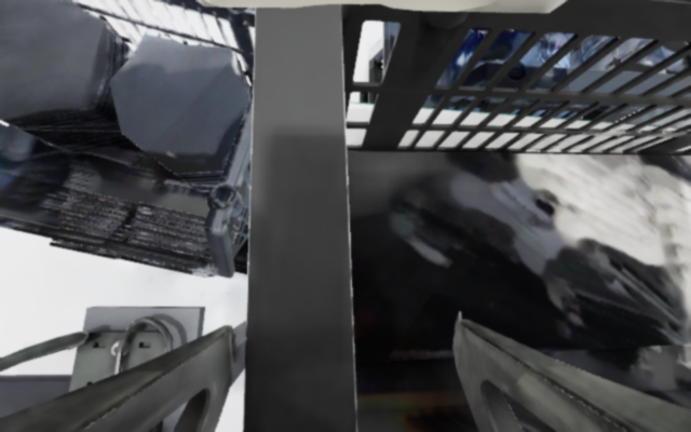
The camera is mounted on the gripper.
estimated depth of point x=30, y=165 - 456 millimetres.
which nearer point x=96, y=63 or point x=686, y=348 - Point x=686, y=348.
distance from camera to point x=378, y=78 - 906 millimetres.
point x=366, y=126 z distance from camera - 244 millimetres.
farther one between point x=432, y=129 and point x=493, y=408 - Point x=432, y=129.
